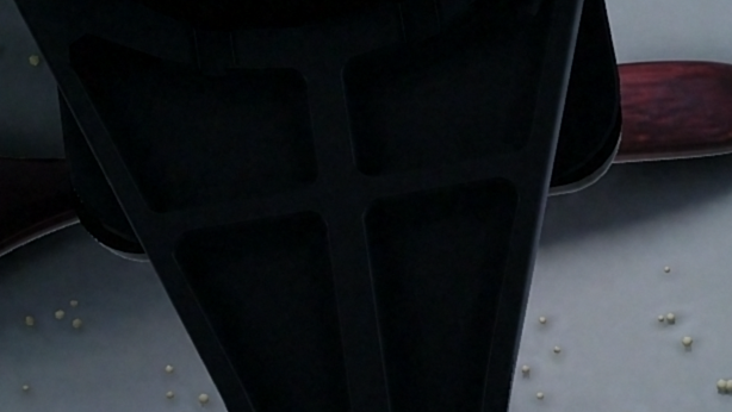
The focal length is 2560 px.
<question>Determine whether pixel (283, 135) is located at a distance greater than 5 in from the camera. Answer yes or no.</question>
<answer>Yes</answer>
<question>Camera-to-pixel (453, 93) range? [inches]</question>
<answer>Close to 9.4 in.</answer>
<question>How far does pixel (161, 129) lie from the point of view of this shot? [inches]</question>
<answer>Somewhere near 9.4 in.</answer>
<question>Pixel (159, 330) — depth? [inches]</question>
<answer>Pixel (159, 330) sits about 14.5 in away.</answer>
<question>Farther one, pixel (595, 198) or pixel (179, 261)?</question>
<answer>It's pixel (595, 198).</answer>
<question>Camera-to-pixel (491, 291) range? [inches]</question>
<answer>Roughly 9.0 in.</answer>
